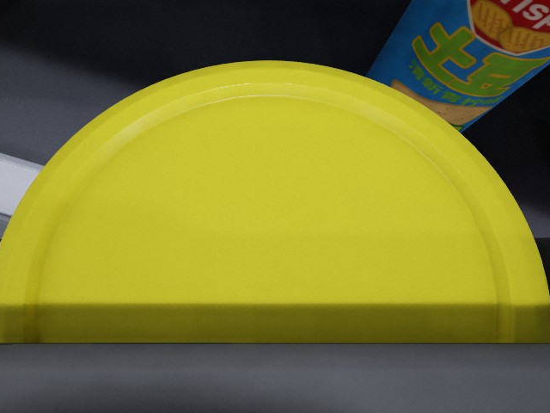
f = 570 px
Looking at point (x=351, y=27) and point (x=289, y=66), what sits nearer the lens is point (x=289, y=66).
The distance between the lens and point (x=48, y=313) is 7.0cm.
The distance separating point (x=48, y=313) and point (x=289, y=66) is roughly 4.8cm.
Of point (x=312, y=160) and point (x=397, y=28), the one in front from the camera's view is point (x=312, y=160).
